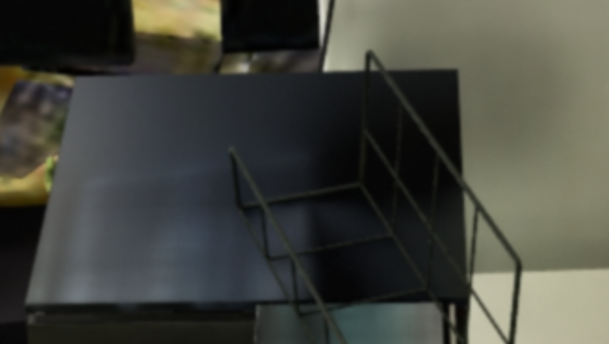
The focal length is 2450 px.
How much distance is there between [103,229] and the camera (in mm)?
1665

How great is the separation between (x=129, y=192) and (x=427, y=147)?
21.5 centimetres

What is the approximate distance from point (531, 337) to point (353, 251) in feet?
2.136

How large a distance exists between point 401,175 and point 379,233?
2.92 inches

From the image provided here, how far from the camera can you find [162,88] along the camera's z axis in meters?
1.826

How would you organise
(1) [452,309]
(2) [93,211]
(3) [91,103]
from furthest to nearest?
(3) [91,103], (2) [93,211], (1) [452,309]

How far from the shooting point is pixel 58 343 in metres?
1.607

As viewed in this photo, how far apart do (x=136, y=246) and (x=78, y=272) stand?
0.047m

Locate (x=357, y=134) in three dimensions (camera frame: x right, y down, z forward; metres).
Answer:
(0.038, -0.027, 1.758)

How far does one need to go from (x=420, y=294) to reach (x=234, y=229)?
14.8 centimetres

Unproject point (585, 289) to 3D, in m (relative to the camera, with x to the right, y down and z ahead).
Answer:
(0.265, 0.110, 2.311)

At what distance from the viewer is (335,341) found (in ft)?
5.084

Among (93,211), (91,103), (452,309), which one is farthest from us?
(91,103)

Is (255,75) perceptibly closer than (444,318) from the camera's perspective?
No

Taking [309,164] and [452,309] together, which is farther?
[309,164]

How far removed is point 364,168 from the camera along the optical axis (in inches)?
67.67

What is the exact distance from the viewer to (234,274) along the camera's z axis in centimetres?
161.3

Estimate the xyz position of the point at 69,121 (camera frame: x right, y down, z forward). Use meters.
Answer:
(-0.171, -0.037, 1.790)

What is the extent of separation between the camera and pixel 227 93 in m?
1.815

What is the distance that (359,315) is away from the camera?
1.573 meters

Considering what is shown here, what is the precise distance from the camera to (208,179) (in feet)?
5.624

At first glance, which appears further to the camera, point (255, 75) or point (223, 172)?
point (255, 75)

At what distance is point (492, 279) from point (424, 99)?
22.16 inches
